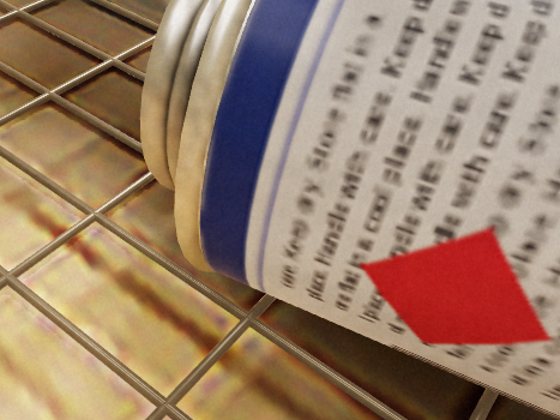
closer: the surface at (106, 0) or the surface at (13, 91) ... The surface at (13, 91)
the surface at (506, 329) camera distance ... 0.069 meters
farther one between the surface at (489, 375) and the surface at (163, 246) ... The surface at (163, 246)
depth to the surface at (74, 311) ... 0.104 meters
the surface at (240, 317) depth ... 0.106 meters
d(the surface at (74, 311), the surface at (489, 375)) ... 0.074 meters
